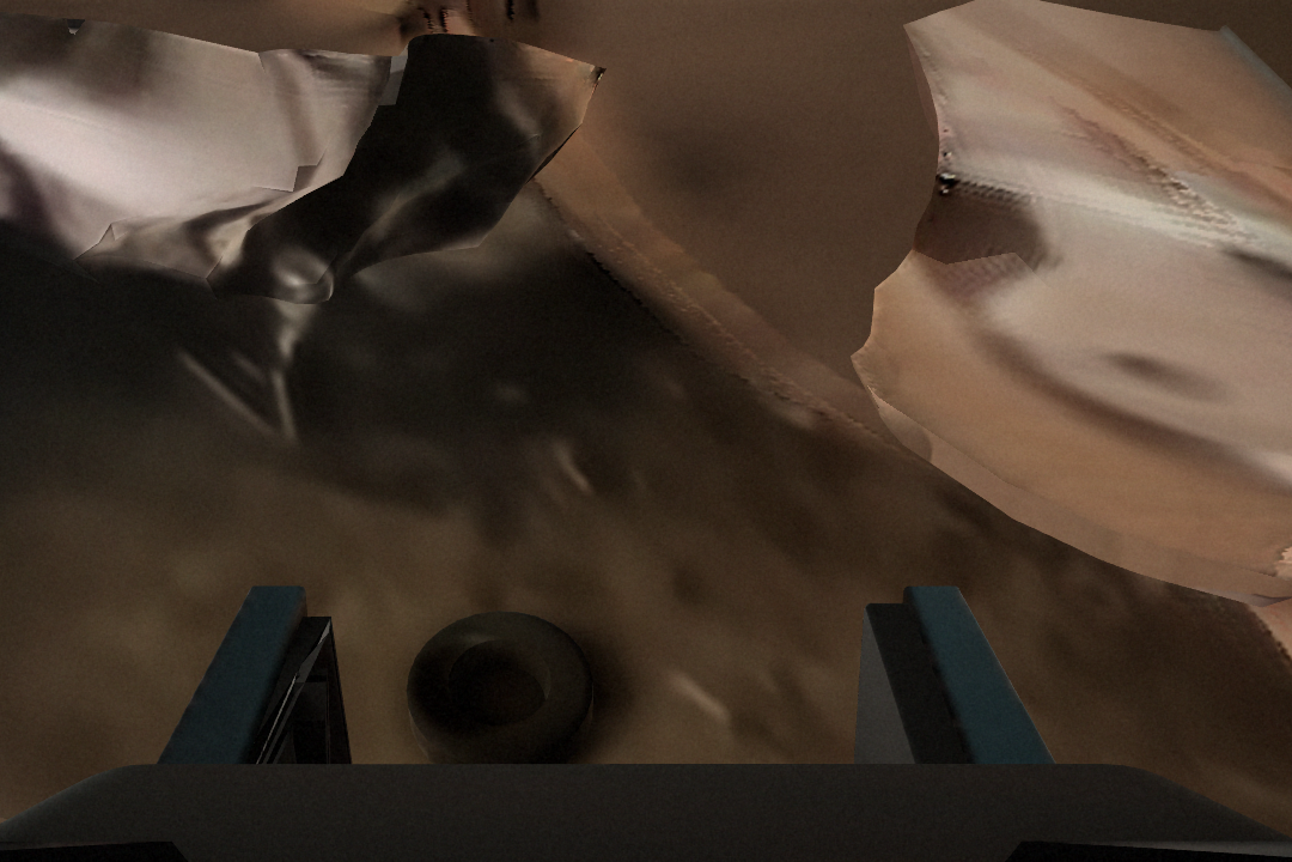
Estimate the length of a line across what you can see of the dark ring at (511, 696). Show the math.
True span ≈ 2.8 cm
Edges: (406, 687), (593, 687)
Span in pixels = 593 - 406 = 187 px
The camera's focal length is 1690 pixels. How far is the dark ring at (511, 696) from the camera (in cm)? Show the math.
Depth = focal length · true span / span in pixels = 1690 · 2.8 / 187 = 25.3 cm
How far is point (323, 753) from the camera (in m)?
0.106
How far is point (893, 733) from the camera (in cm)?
10.8
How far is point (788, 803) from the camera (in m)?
0.028
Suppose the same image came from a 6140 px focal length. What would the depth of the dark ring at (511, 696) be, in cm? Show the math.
Depth = focal length · true span / span in pixels = 6140 · 2.8 / 187 = 91.9 cm
